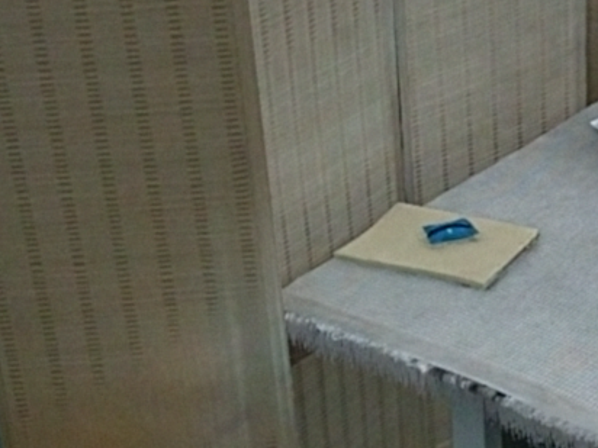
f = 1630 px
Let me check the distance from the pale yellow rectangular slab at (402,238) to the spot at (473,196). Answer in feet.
approximately 0.7 ft
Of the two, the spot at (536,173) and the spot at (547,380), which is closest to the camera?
the spot at (547,380)
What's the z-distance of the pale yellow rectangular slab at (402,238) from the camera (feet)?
approximately 9.5 ft
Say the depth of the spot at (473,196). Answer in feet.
approximately 10.0 ft
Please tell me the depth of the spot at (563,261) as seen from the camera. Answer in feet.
approximately 9.2 ft
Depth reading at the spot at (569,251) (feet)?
approximately 9.3 ft
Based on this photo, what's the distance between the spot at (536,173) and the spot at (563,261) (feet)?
approximately 1.2 ft
